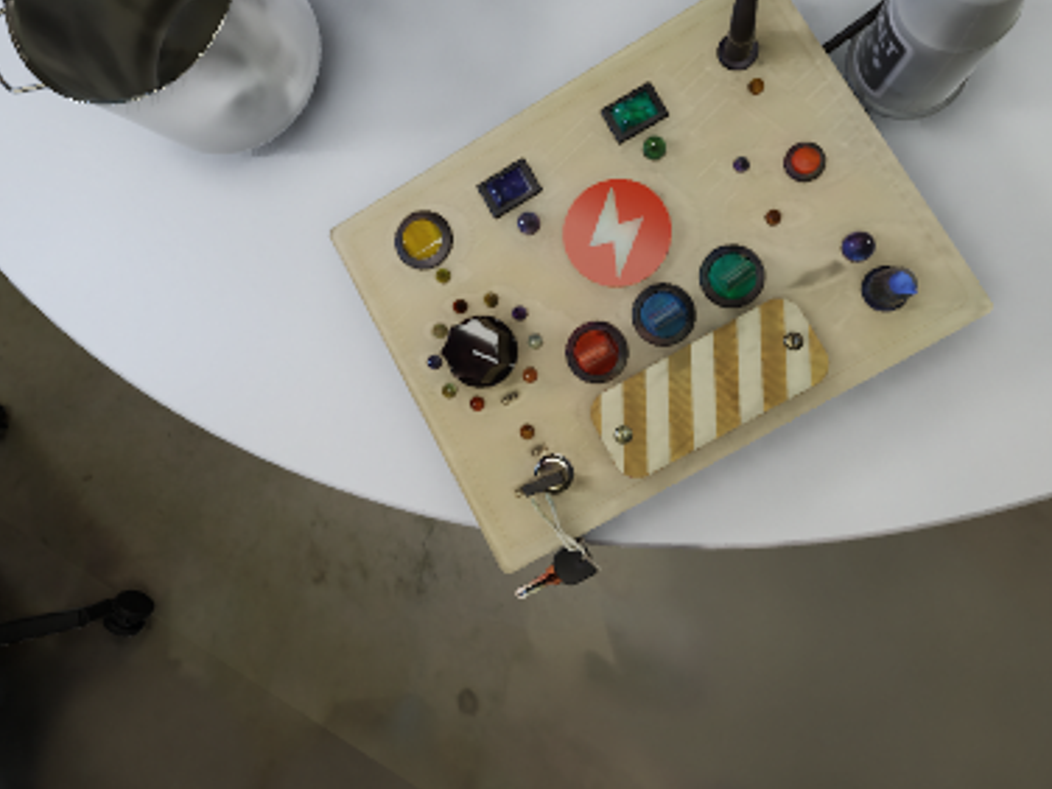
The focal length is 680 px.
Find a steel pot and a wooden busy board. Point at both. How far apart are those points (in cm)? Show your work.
Steel pot: at (160, 48), depth ≈ 31.8 cm
Wooden busy board: at (770, 219), depth ≈ 23.9 cm
Gap across the image ≈ 27.7 cm
Depth gap = 31.8 − 23.9 = 7.9 cm
Distance = √(gap across the image² + depth gap²) = √(27.7² + 7.9²) = 28.8 cm
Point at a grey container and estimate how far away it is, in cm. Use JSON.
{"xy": [935, 23], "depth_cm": 21.0}
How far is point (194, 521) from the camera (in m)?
1.09
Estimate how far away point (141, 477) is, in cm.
110.9
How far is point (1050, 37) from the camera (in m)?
0.26
